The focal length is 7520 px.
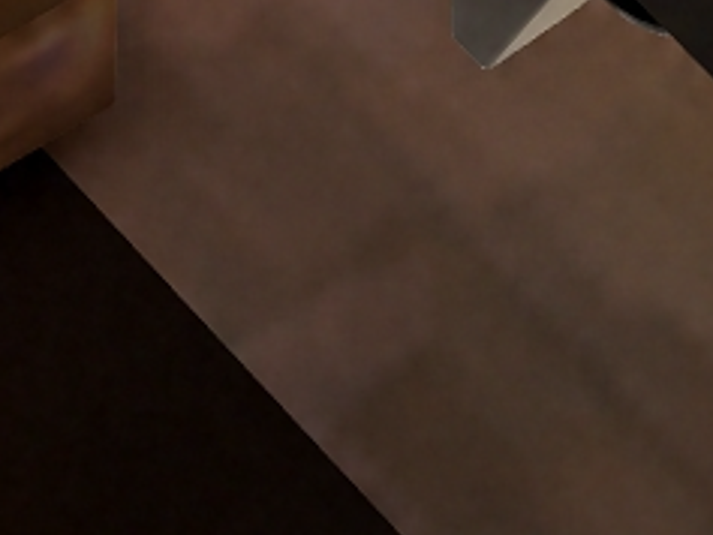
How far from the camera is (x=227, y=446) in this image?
591mm

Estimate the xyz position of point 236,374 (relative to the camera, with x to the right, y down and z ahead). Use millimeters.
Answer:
(-10, 8, 595)

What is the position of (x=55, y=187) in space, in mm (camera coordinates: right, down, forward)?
(-24, -6, 603)

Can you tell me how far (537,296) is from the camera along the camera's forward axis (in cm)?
59.9

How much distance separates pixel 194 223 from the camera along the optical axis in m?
0.602

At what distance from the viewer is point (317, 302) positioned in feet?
1.963

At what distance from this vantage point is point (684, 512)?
1.933ft

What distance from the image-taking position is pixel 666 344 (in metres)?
0.598

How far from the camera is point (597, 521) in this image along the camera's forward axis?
58.8 cm

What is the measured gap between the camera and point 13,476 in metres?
0.589

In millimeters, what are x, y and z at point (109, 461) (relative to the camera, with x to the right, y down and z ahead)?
(-19, 15, 590)

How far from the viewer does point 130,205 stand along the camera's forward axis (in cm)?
60.3
